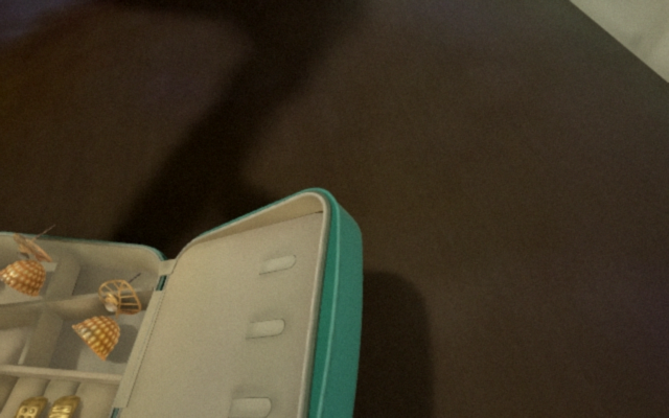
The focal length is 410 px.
Which is closer to the camera if you compare the spot at pixel column 666, row 347 and the gold ring at column 69, row 408? Of the spot at pixel column 666, row 347 and the gold ring at column 69, row 408, the camera is closer to the gold ring at column 69, row 408.
Camera-to-spot at pixel column 599, row 214 range? Report lengths in cm. A rough figure will do. The spot at pixel column 599, row 214 has a depth from the camera of 26 centimeters.
Depth estimate for the spot at pixel column 33, row 186, please. Report lengths in cm. A rough figure will do. The spot at pixel column 33, row 186 lies at roughly 24 centimeters from the camera.
What's the z-distance of the spot at pixel column 645, row 200 from the camera? Report lengths in cm. A rough figure will do. Looking through the camera, the spot at pixel column 645, row 200 is about 28 centimeters away.
Estimate the real-world distance between the spot at pixel column 599, row 214 and the spot at pixel column 6, row 83. Report lengths in cm. A rough figure will do. The actual distance between the spot at pixel column 599, row 214 and the spot at pixel column 6, row 83 is close to 42 centimeters.
Where along the depth axis is the spot at pixel column 221, row 124, counting from the camera? Report lengths in cm. A rough figure will do. The spot at pixel column 221, row 124 lies at roughly 29 centimeters from the camera.
